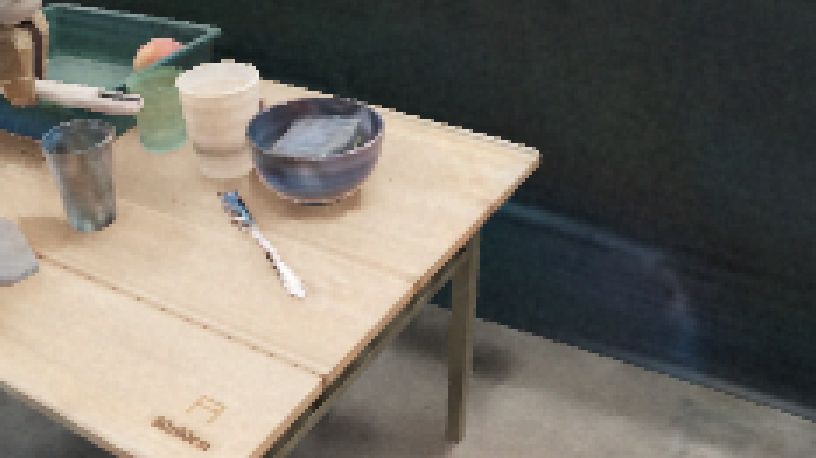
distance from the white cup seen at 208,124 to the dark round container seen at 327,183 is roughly 15.2 centimetres
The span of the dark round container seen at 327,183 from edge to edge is 13.0 centimetres.
